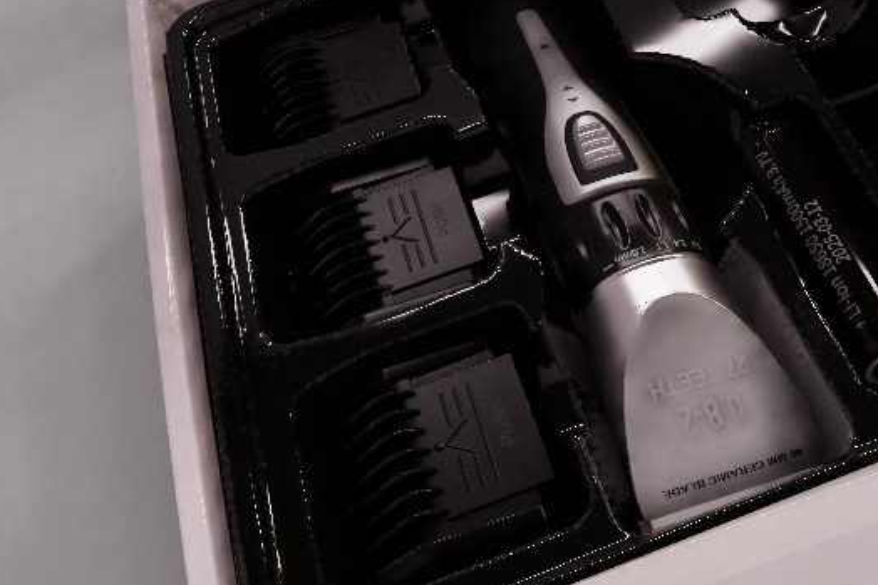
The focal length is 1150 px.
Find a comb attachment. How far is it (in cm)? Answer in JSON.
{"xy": [402, 451], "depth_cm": 23.3}
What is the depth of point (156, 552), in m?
0.288
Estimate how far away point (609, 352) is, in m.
0.244
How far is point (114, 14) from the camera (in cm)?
43.1
